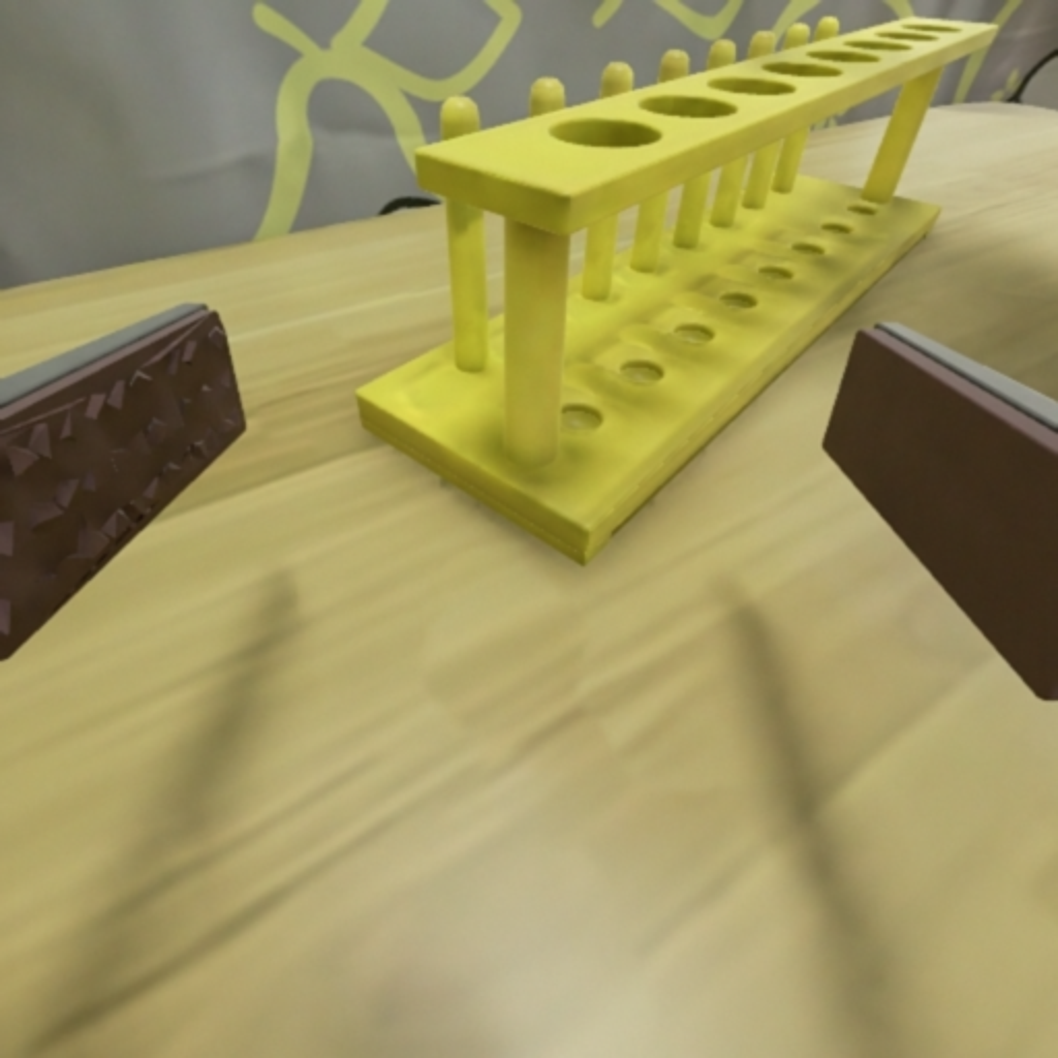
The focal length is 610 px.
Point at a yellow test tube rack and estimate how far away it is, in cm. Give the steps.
Pixel: (660, 335)
Endpoints: (537, 79), (802, 353)
Span in pixels = √((802 − 537)² + (353 − 79)²) = 381 px
True span ≈ 11.2 cm
Depth = focal length × true span ÷ span in pixels = 610 × 11.2 ÷ 381 = 17.9 cm
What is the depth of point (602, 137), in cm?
12.7
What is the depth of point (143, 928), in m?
0.09
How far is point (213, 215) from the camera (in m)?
0.27
